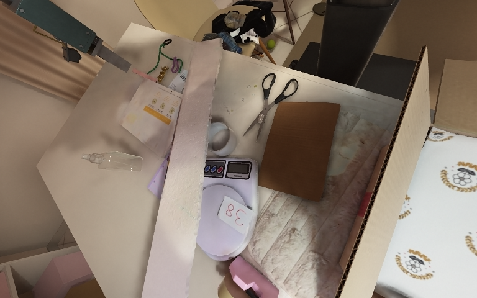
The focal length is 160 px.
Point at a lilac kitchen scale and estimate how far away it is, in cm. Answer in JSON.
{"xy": [225, 176], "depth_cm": 39.1}
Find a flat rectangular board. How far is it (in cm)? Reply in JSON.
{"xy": [306, 146], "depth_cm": 36.2}
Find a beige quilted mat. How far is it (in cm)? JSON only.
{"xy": [307, 241], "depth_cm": 32.2}
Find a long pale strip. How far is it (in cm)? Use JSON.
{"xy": [173, 218], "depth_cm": 29.9}
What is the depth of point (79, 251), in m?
1.44
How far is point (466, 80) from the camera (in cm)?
21.4
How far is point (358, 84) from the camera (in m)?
0.83
